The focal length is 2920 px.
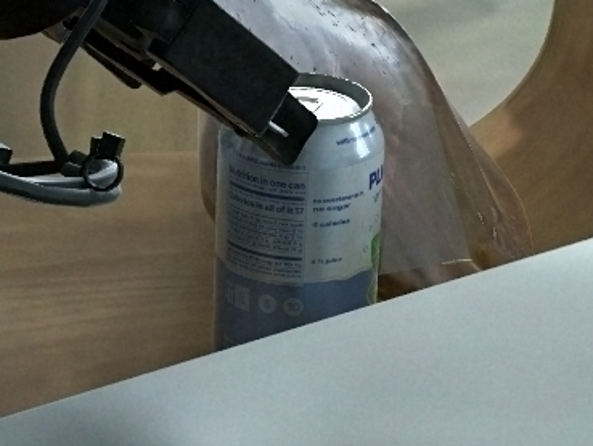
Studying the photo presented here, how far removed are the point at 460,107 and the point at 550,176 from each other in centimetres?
157.2

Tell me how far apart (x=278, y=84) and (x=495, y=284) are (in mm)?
486

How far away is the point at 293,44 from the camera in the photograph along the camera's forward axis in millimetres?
1258

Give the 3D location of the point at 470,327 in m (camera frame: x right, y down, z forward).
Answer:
(0.032, 0.019, 0.531)

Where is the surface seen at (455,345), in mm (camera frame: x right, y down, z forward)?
(29, 22, 524)

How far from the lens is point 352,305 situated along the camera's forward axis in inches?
45.59

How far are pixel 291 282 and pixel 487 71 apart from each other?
1.85 meters

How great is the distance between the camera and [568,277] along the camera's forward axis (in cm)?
54.9

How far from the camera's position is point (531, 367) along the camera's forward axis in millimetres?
517

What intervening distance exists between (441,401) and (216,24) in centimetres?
51.0

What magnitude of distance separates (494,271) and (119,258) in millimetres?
746

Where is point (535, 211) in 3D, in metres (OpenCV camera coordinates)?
(0.108, -0.005, 1.318)

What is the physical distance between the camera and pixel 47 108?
926 mm

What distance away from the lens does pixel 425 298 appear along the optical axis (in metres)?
0.54

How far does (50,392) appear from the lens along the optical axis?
1.17 meters

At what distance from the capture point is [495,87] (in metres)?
2.94

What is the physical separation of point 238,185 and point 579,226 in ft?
0.69

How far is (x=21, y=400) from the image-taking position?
45.85 inches
